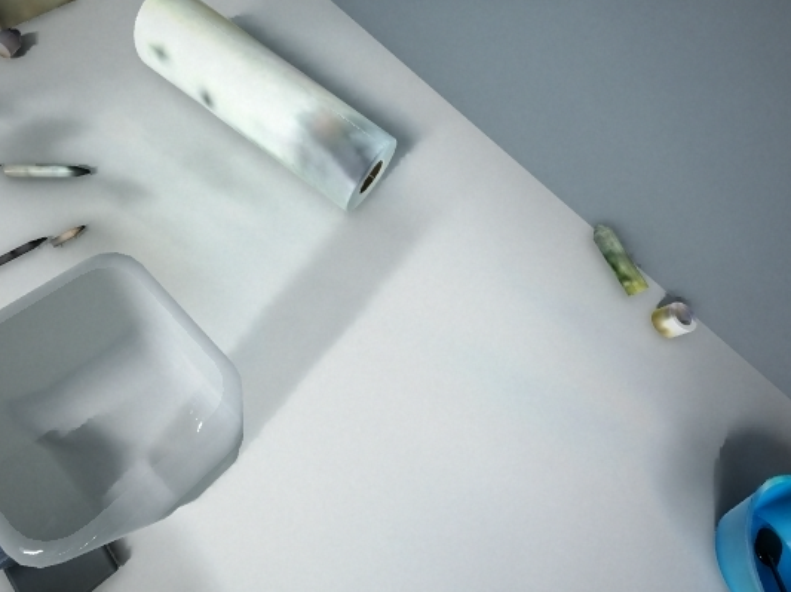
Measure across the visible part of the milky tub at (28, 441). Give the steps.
Physical span ≈ 9.4 cm
Edges: (15, 299), (148, 526)
Span in the image = sqrt((148 - 15)^2 + (526 - 299)^2) = 263 px
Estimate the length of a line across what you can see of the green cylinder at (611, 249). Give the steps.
Physical span ≈ 10.5 cm
Edges: (596, 225), (639, 292)
Span in the image = sqrt((639 - 596)^2 + (292 - 225)^2) = 80 px
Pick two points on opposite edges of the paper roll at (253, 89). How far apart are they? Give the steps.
Physical span ≈ 32.0 cm
Edges: (141, 8), (378, 180)
Span in the image = sqrt((378 - 141)^2 + (180 - 8)^2) = 293 px
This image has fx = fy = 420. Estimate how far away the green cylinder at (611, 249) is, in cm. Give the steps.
Distance from the camera = focal length * physical span / span in the image = 420 * 10.5 / 80 = 55.1 cm
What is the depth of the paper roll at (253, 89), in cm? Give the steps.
Distance from the camera = focal length * physical span / span in the image = 420 * 32.0 / 293 = 45.9 cm
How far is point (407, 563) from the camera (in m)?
0.384
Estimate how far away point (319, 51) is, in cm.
63.1
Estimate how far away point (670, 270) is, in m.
0.570
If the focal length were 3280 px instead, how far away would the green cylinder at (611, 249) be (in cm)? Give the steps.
Distance from the camera = focal length * physical span / span in the image = 3280 * 10.5 / 80 = 430.5 cm
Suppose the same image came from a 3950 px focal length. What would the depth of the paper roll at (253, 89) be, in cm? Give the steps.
Distance from the camera = focal length * physical span / span in the image = 3950 * 32.0 / 293 = 431.4 cm
